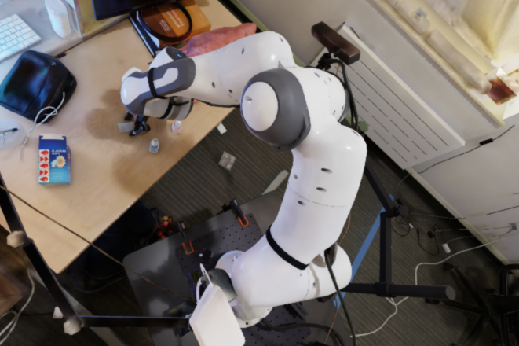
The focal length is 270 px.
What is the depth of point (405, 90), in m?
1.88
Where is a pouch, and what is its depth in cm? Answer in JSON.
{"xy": [25, 82], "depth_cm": 83.5}
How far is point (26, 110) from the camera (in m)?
0.82
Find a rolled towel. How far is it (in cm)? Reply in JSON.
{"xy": [462, 64], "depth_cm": 166.4}
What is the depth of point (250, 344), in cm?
84.2
